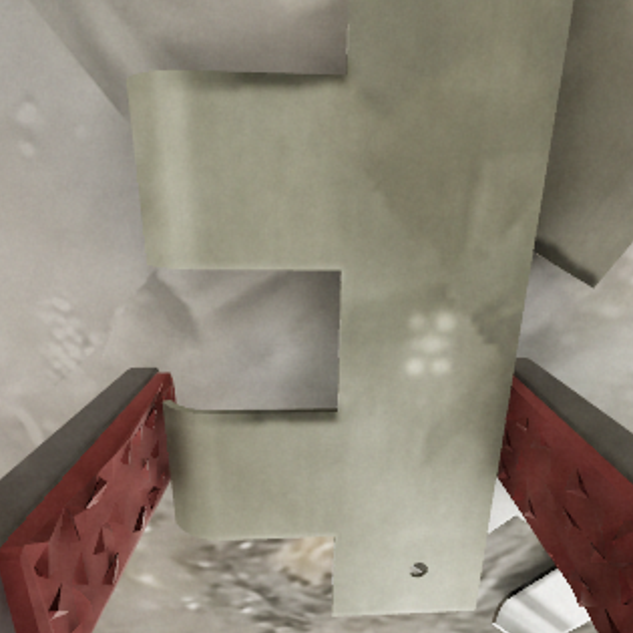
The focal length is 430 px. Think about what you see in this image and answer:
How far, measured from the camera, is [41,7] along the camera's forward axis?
0.075 metres

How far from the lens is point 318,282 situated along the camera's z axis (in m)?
0.084

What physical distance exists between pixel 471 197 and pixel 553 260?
3.0 centimetres

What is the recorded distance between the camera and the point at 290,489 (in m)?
0.065

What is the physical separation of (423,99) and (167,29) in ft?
0.154

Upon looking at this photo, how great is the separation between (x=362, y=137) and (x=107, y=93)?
0.051m

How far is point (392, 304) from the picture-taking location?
58mm

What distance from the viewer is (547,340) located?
0.084m

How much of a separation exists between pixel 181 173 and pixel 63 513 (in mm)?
39

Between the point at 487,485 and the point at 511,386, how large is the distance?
17 millimetres

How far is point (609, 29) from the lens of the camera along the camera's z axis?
0.066 metres

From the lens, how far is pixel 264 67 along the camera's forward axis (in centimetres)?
7.4

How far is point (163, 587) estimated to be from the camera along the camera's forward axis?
121 millimetres

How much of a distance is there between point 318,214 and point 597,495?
0.044 meters

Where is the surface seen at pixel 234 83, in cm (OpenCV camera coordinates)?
(-0.9, -2.6, 5.1)

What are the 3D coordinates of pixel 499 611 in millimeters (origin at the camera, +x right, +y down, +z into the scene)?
(47, 77, 106)

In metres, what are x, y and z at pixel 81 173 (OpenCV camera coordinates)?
(-0.043, -0.025, 0.083)

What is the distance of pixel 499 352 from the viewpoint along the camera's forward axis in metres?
0.061
